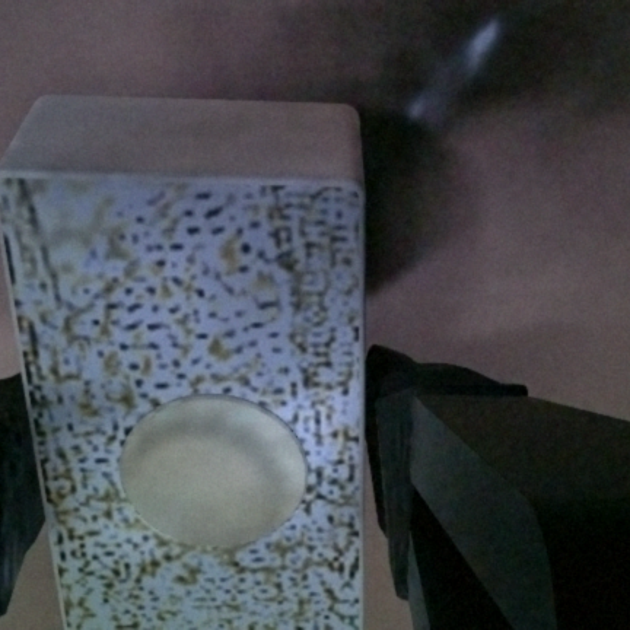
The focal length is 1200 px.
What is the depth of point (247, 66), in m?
0.149
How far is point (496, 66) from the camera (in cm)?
14.9
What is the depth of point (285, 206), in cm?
11.5
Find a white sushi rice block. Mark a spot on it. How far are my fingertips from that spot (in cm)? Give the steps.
Where the fingertips would meet: pixel (214, 380), depth ≈ 14.9 cm
White sushi rice block: pixel (234, 359), depth ≈ 12.3 cm
Forward = object depth - fingertip depth = 12.3 - 14.9 = -2.6 cm
Right of the fingertips ≈ 0.4 cm
Down from the fingertips ≈ -0.4 cm
Distance = sqrt(forward^2 + right^2 + down^2) = sqrt((-2.6)^2 + 0.4^2 + (-0.4)^2) = 2.7 cm
